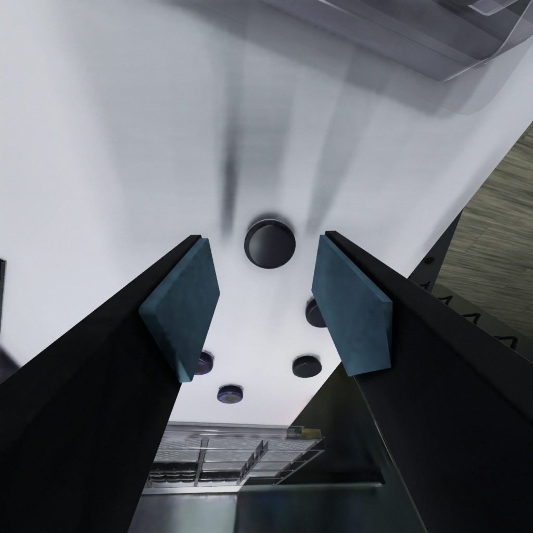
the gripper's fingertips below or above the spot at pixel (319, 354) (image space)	Above
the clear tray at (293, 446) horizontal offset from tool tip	4.7 centimeters to the right
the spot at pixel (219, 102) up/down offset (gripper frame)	6.2 centimeters up
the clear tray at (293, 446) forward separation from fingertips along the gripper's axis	1.6 centimeters
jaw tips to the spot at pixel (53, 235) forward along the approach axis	3.8 centimeters
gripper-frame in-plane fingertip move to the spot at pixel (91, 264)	11.6 centimeters to the left, 1.8 centimeters down
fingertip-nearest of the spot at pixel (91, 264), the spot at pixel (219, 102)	The spot at pixel (219, 102)
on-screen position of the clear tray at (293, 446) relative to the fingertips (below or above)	Below
